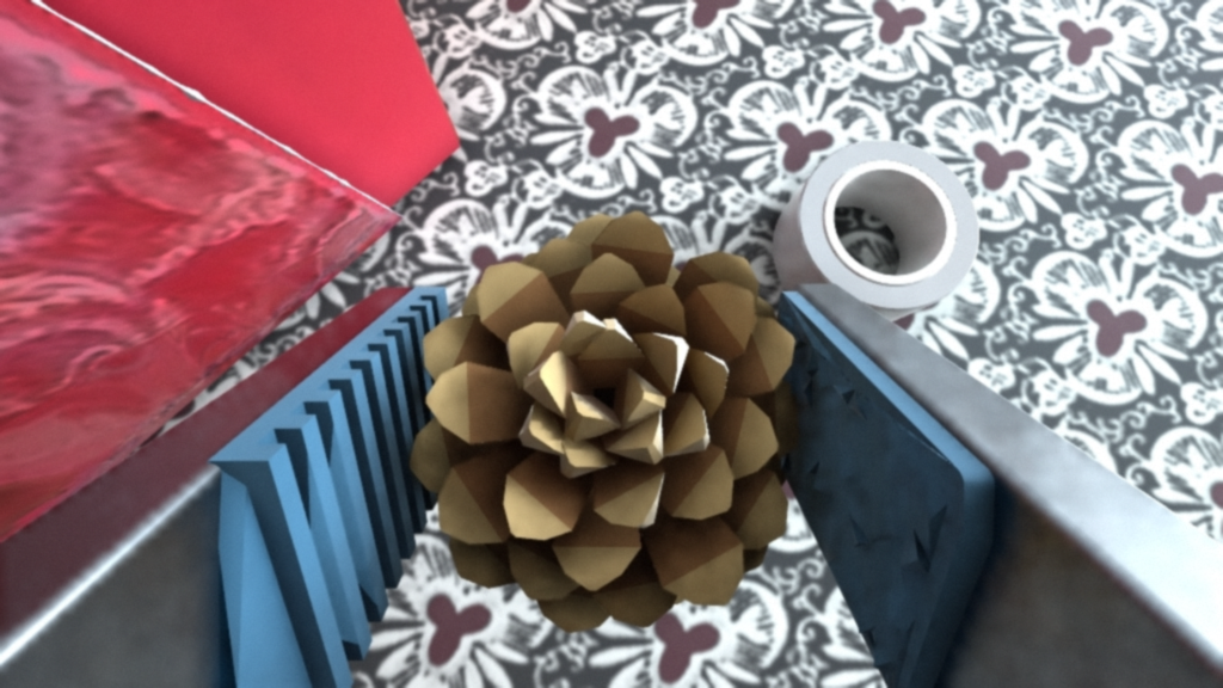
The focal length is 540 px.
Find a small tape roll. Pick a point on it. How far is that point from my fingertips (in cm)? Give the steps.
Where the fingertips would meet: at (608, 366), depth ≈ 7.6 cm
Small tape roll: at (853, 171), depth ≈ 11.8 cm
Ahead = object depth - fingertip depth = 11.8 - 7.6 = 4.2 cm
Right of the fingertips ≈ 5.3 cm
Down from the fingertips ≈ -4.1 cm
Distance = sqrt(ahead^2 + right^2 + down^2) = sqrt(4.2^2 + 5.3^2 + (-4.1)^2) = 7.9 cm
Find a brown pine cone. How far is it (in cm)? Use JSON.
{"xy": [626, 508], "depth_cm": 4.7}
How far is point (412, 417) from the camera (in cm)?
6.1
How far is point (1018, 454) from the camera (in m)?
0.035
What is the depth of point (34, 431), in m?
0.098
